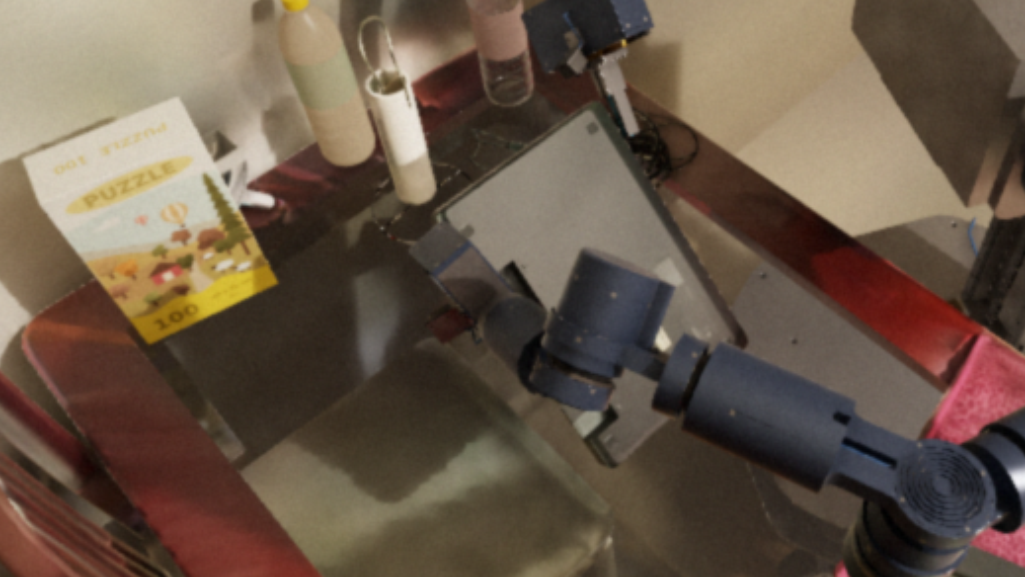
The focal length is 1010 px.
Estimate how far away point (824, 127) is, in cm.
250.0
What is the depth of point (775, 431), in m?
0.694
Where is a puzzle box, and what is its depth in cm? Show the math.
Position in the image: (164, 226)
Opposite edges: (81, 257), (222, 181)
Size in the image = sqrt((222 - 81)^2 + (257 - 181)^2) = 160 px
Physical size ≈ 16.4 cm
Distance = focal length * physical size / size in the image = 1010 * 16.4 / 160 = 103.5 cm
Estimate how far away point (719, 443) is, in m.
0.716
